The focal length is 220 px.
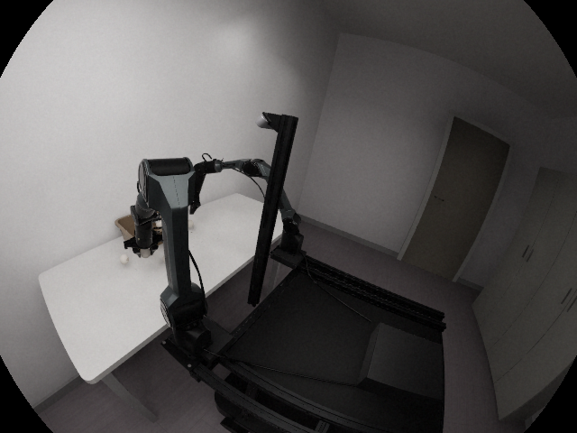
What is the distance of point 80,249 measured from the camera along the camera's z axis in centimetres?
62.8

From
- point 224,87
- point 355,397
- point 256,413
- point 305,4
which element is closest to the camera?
point 256,413

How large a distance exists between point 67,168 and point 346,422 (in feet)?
3.794

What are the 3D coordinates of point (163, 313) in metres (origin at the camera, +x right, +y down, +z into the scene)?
(-0.268, 0.208, 0.389)

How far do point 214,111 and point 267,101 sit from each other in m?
0.572

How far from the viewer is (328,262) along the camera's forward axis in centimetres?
240.8

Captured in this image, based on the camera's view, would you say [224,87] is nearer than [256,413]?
No

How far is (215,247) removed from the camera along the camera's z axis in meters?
0.955

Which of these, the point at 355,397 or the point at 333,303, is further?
the point at 333,303

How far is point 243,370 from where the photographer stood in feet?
1.488

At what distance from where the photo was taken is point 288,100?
1797mm

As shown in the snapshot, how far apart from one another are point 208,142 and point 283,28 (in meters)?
1.092

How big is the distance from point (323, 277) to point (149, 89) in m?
1.089

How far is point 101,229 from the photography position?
71.5 centimetres

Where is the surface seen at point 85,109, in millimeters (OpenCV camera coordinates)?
(-723, -380, 477)

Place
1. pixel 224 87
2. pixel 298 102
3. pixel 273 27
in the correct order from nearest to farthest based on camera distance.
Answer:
pixel 224 87 < pixel 273 27 < pixel 298 102

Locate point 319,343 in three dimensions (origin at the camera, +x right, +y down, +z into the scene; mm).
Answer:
(96, 391, 600)

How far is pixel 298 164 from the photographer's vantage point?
2639 mm

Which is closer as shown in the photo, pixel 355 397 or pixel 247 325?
pixel 355 397

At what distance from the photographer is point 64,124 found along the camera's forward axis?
42.4cm

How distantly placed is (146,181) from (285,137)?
30.8 cm

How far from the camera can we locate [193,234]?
0.999m

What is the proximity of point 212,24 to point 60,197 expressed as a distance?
3.426ft
